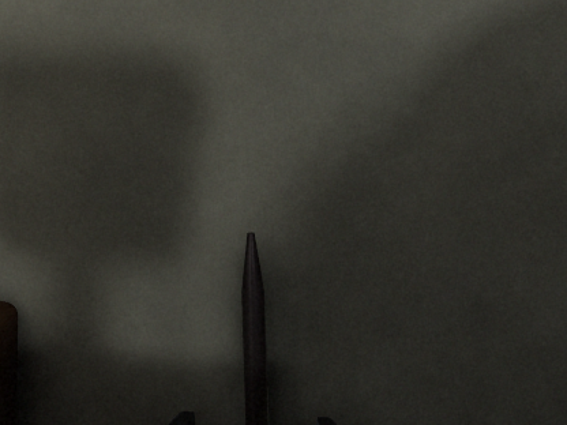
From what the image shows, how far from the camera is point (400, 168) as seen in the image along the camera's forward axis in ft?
0.358

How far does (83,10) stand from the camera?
11.2 cm

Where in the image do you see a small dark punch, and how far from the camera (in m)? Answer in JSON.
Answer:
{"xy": [254, 294], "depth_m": 0.114}

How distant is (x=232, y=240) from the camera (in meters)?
0.118

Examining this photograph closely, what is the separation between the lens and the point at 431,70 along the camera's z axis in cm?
10.4

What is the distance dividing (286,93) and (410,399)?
0.237ft

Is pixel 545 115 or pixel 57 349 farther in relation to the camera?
pixel 57 349

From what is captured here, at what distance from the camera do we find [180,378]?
0.419 ft

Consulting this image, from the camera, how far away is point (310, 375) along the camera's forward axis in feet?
0.402

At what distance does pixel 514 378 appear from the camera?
115mm

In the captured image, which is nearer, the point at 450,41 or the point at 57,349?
the point at 450,41

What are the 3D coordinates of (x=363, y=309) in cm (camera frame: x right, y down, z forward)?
(1.7, 2.1, 11.7)

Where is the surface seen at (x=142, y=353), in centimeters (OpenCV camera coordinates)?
(-3.4, 3.4, 12.8)

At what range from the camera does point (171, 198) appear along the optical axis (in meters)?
0.118

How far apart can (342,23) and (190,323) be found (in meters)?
0.074

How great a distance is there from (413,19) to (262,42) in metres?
0.030
